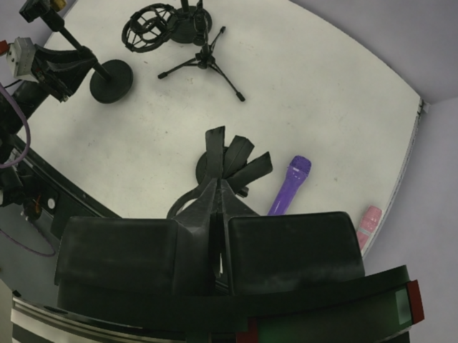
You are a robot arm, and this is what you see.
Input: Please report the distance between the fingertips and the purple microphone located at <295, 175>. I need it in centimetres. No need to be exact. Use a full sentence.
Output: The distance from the fingertips to the purple microphone located at <295, 175> is 32 centimetres.
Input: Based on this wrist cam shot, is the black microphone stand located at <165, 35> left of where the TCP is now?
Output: yes
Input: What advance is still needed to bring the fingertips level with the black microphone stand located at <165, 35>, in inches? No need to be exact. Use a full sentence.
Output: The approach depth from the fingertips to the black microphone stand located at <165, 35> is about 10 inches.
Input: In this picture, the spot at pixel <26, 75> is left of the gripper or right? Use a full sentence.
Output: The lateral correction needed for the spot at pixel <26, 75> is to the left.
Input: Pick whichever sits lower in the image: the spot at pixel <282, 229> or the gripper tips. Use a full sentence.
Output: In the image, the spot at pixel <282, 229> appears lower than the gripper tips.
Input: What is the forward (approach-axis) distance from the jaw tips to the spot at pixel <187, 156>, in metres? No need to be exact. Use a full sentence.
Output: In the gripper's forward direction, the gap from the tips to the spot at pixel <187, 156> measures 0.23 metres.
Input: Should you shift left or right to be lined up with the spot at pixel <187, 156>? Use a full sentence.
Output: Relative to my fingers, the spot at pixel <187, 156> is on my left.
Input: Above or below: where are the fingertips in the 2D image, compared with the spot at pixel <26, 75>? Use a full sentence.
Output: In the 2D image, the fingertips are below the spot at pixel <26, 75>.
